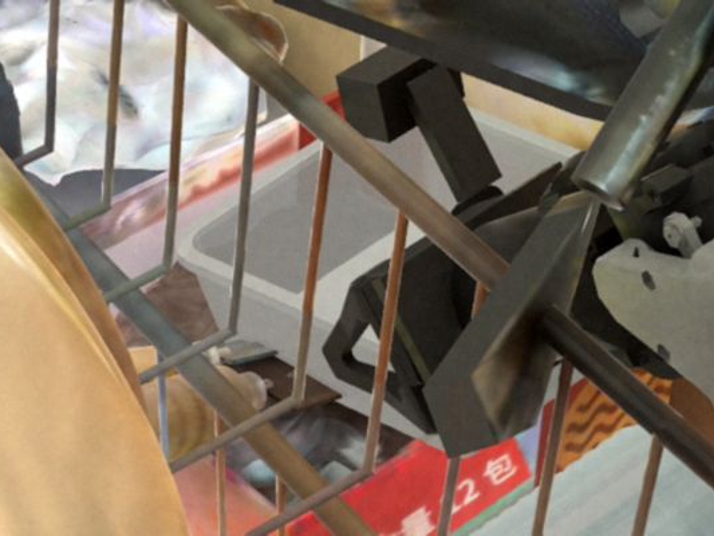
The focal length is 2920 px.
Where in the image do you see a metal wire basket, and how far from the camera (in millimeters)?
(517, 345), 612 millimeters

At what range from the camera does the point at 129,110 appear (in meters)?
1.473

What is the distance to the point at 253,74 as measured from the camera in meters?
0.686

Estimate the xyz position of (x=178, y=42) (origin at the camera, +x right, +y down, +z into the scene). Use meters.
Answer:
(-0.044, -0.055, 0.713)

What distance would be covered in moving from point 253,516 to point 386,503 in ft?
0.196

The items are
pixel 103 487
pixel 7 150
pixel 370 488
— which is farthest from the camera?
pixel 370 488

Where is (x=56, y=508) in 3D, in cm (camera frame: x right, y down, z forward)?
(-5.2, 4.2, 51.0)

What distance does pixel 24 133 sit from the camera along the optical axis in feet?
4.818

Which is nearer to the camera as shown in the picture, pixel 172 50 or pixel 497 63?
pixel 497 63

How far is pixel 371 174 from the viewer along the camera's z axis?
65.7cm

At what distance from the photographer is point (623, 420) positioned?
4.333 feet

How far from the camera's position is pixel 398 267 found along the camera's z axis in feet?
2.173

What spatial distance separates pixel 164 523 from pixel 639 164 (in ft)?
0.483

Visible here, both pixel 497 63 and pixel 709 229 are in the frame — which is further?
pixel 709 229

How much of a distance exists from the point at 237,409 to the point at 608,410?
54.0cm

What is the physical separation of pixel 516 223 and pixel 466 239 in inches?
17.00

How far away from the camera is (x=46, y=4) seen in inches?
61.11

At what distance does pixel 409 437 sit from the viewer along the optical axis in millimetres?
1268
